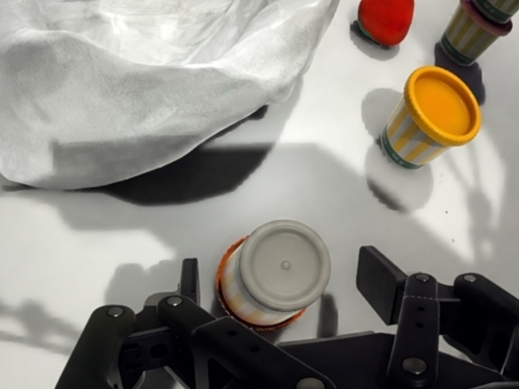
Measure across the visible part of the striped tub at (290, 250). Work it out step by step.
True size ≈ 3.6 cm
Opposite edges: (243, 241), (308, 305)
Size in the image = sqrt((308 - 243)^2 + (305 - 241)^2) = 91 px
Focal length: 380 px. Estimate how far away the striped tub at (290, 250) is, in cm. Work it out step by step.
Distance from the camera = focal length * true size / size in the image = 380 * 3.6 / 91 = 15.0 cm
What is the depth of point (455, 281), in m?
0.116
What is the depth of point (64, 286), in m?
0.188
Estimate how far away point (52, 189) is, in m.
0.209
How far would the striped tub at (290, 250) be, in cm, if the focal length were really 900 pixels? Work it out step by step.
Distance from the camera = focal length * true size / size in the image = 900 * 3.6 / 91 = 35.6 cm
